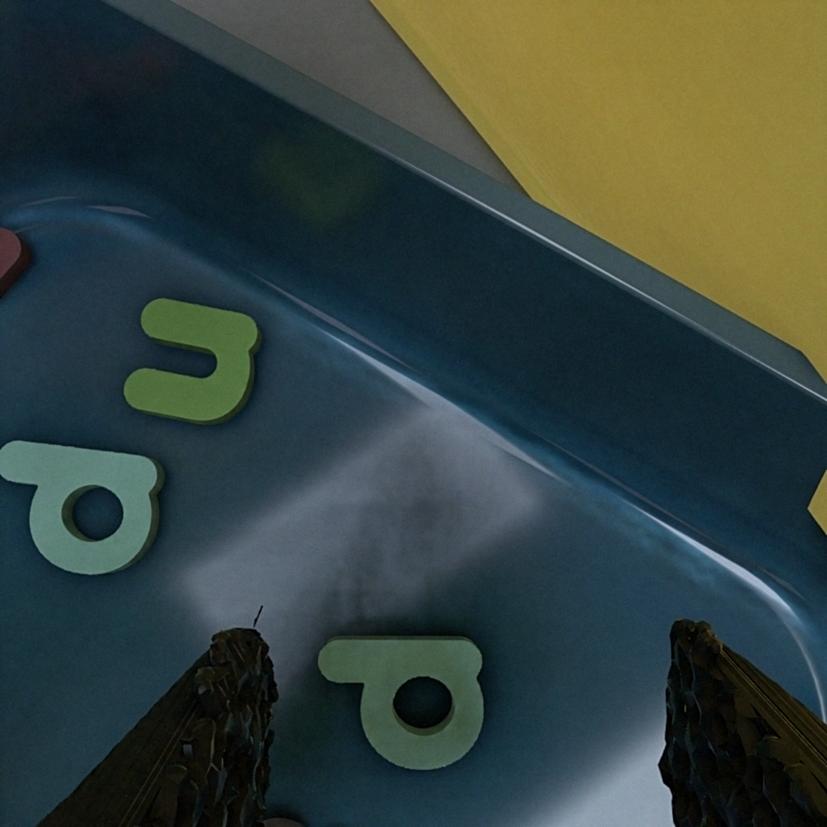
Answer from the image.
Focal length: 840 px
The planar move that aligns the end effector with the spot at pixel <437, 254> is 2 millimetres left and 27 millimetres up.
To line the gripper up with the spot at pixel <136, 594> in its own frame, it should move 62 millimetres left and 43 millimetres down.
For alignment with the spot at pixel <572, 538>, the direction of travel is right.
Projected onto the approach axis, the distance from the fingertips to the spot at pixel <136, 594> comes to 59 millimetres.
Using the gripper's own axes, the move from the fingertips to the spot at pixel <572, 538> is 27 millimetres right, 36 millimetres down and 69 millimetres forward.
